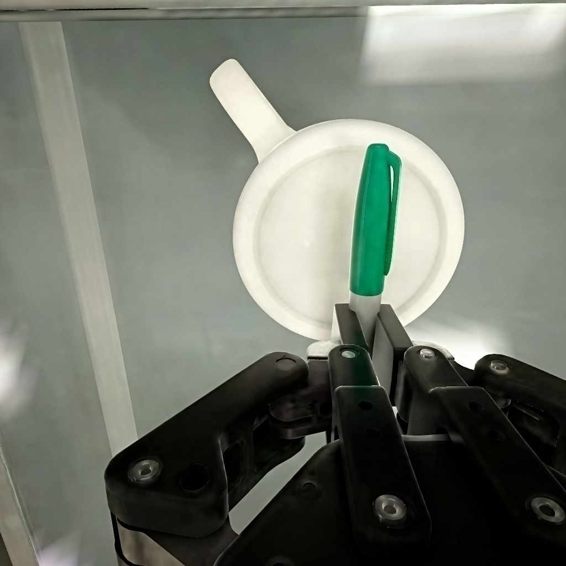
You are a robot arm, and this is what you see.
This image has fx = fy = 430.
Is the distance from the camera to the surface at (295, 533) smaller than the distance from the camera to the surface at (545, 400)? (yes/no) Yes
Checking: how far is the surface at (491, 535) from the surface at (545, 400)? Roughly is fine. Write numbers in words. Five centimetres
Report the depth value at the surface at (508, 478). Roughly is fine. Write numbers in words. Eight centimetres
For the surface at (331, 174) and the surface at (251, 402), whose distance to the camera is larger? The surface at (331, 174)
